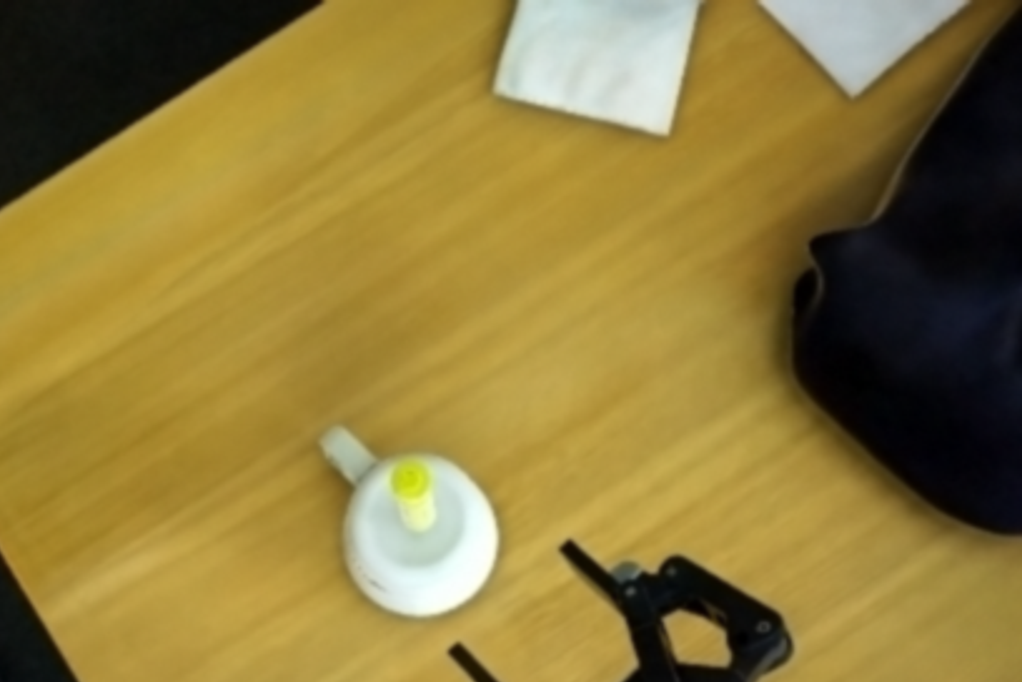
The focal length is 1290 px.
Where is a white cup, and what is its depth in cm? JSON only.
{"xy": [459, 570], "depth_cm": 71.0}
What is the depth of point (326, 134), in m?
0.85
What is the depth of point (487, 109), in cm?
84.3
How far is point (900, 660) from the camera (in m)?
0.77
